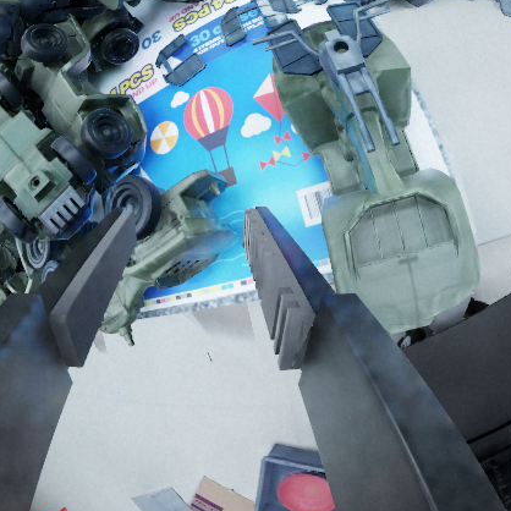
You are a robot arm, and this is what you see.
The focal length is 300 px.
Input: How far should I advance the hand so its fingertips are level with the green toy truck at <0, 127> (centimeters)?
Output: Roughly 14.3 centimeters
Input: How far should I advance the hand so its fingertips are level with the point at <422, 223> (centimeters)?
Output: Roughly 2.1 centimeters
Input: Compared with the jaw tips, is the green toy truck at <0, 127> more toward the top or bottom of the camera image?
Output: Top
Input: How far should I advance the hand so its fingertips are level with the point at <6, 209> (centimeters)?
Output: Roughly 9.0 centimeters
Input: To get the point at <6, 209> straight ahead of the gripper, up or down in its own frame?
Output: Down
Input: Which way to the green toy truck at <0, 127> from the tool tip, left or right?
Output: Left
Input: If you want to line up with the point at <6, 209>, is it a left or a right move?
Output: Left
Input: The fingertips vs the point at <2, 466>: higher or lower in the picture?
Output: Higher
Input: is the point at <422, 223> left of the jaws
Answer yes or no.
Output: No
